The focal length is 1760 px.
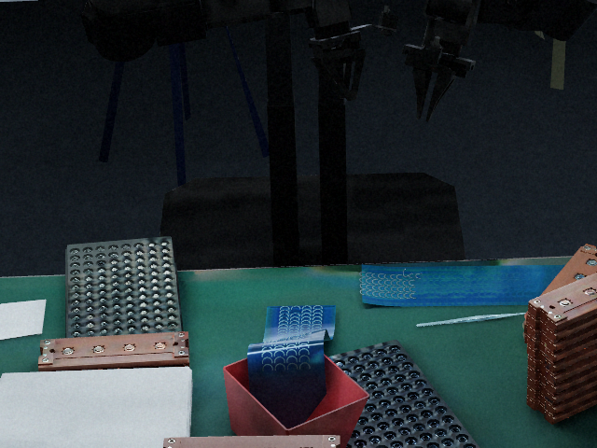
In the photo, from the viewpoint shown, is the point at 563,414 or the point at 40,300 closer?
the point at 563,414

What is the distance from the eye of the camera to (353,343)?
2.339 m

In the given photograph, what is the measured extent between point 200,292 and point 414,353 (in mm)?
328

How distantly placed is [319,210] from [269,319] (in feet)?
4.010

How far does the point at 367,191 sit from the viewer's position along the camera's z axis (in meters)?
3.653

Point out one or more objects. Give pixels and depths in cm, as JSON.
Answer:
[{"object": "white note paper", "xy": [28, 312], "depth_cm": 241.7}, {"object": "blue patterned sheet", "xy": [284, 370], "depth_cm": 214.2}]

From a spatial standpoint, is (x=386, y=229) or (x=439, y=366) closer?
(x=439, y=366)

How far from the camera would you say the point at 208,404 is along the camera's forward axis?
7.336 feet

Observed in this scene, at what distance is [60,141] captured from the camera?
4.358 m

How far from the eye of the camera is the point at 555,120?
4375mm

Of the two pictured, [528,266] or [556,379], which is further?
[528,266]

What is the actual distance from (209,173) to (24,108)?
23.60 inches

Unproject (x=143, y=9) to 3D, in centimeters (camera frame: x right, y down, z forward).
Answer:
(-23.3, -32.2, 264.5)

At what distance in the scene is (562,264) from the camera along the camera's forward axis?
2.484 m

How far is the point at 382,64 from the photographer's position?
4.659 metres

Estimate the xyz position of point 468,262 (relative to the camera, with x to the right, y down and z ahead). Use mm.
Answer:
(241, 55, 2494)

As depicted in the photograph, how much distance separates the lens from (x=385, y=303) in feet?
7.900

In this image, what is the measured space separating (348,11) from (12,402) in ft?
2.815
